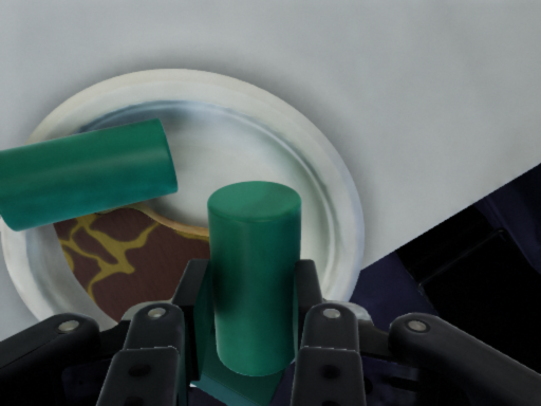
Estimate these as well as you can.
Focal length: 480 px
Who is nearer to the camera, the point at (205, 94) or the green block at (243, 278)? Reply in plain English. Of the point at (205, 94) and the green block at (243, 278), the one in front from the camera's view is the green block at (243, 278).
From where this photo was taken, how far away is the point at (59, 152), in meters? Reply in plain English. The depth of the point at (59, 152) is 0.165 meters.
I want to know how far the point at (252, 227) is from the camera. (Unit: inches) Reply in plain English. The range from the camera to the point at (252, 227) is 5.3 inches.
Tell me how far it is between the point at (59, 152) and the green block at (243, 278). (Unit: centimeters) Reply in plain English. distance from the point at (59, 152) to the green block at (243, 278) is roughly 7.9 centimeters
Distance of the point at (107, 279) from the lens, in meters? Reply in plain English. Relative to the camera, the point at (107, 279) sits at a depth of 0.207 meters.
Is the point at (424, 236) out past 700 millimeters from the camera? No
